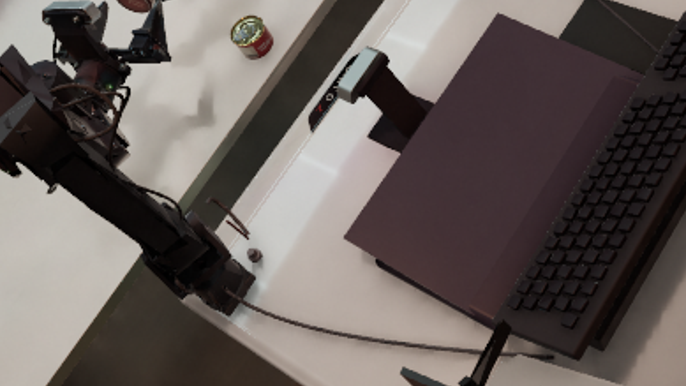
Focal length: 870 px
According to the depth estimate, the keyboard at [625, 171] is 0.91 m from the camera.
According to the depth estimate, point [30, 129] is 0.79 m from the camera.
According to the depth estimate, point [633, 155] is 0.92 m from the camera.
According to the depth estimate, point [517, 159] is 1.03 m from the camera.
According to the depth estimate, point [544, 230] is 0.98 m from the camera.
